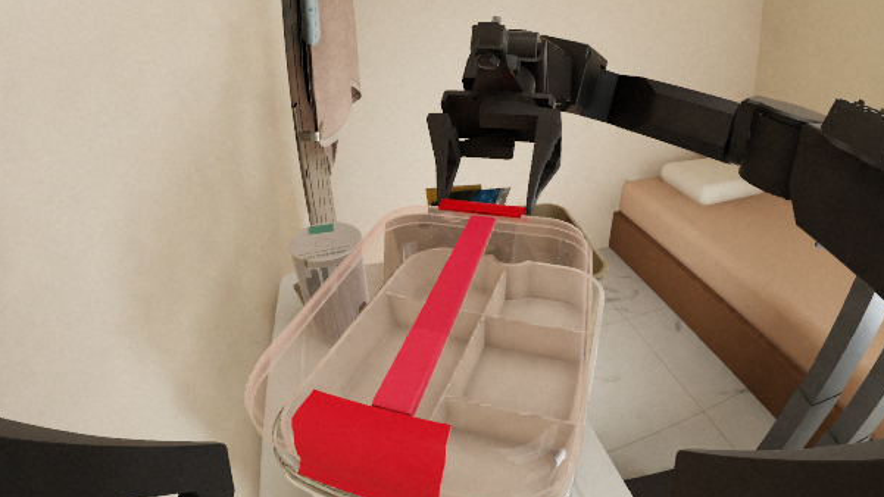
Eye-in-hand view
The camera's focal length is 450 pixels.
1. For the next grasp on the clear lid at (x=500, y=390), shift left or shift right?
right
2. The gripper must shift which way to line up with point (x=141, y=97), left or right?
left
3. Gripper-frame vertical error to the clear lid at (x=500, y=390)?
down: 2 centimetres
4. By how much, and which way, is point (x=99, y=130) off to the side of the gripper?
left: 18 centimetres
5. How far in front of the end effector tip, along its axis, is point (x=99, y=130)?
roughly 8 centimetres
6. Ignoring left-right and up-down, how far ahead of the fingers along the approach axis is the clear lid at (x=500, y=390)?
roughly 12 centimetres
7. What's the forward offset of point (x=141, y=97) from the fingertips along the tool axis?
roughly 13 centimetres
